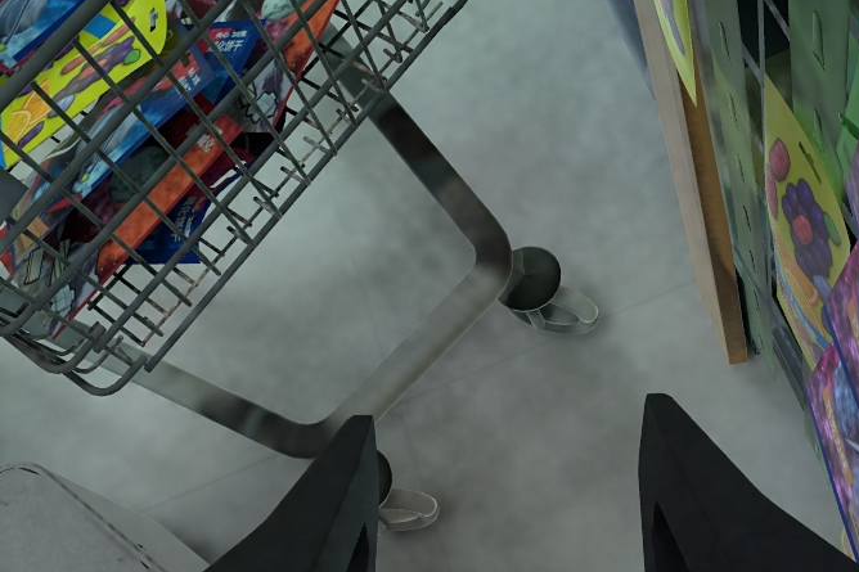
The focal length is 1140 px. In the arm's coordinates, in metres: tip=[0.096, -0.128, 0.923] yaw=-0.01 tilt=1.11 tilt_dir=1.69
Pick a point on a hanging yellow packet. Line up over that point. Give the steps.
Hanging yellow packet: pixel (795, 216)
Going straight down, the gripper lands: below the picture
Error right in the picture ≈ 0.055 m
Error up in the picture ≈ 0.232 m
Picture right, in the arm's axes = (cos(yaw), sin(yaw)) = (cos(-0.01), sin(-0.01)) = (1.000, -0.010)
Picture up, in the arm's axes = (-sin(yaw), cos(yaw)) = (0.010, 1.000)
Move = error right × picture right + error up × picture up = 0.055 × (1.000, -0.010) + 0.232 × (0.010, 1.000) = (0.057, 0.231) m
New position = tip + move = (0.096, -0.128) + (0.057, 0.231) = (0.153, 0.103) m
Distance to move = √(0.057² + 0.231²) = 0.238 m
Already lined up (within 0.02 m)? 0.238 ≥ 0.02, so no
